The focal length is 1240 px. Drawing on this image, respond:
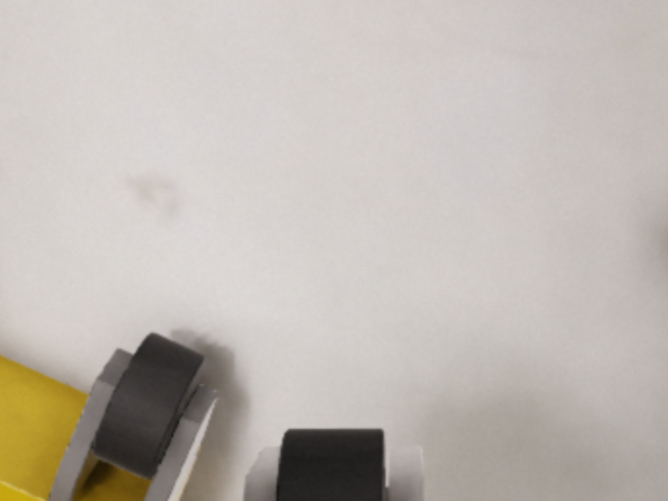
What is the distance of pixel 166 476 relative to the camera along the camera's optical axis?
22.1 centimetres

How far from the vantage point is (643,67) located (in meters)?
0.190

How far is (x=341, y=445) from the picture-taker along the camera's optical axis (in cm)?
13.5

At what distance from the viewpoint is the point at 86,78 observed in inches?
8.49

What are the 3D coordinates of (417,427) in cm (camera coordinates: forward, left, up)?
(23.6, -1.6, -3.3)

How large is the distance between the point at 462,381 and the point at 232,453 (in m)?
0.052

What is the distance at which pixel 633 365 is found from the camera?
8.56 inches

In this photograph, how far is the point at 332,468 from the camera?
0.132 meters

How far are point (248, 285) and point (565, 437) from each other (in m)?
0.065

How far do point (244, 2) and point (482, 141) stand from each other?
1.77 inches

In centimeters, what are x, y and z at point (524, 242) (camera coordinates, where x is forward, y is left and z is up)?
(21.0, -3.3, 0.1)

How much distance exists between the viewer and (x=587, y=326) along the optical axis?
21.6 centimetres

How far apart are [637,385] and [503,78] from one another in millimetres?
62

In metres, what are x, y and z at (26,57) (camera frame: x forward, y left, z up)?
(0.217, 0.053, 0.034)

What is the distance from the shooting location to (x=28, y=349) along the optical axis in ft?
0.822

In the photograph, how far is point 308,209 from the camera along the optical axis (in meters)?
0.218
